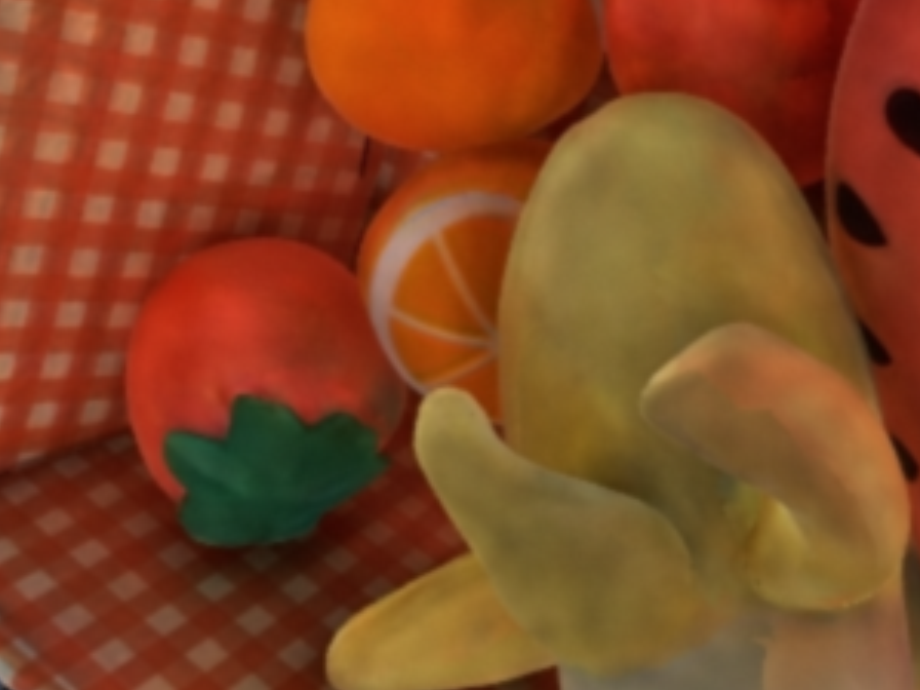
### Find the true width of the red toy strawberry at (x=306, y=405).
about 4.6 centimetres

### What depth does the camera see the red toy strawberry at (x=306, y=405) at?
about 19.6 centimetres

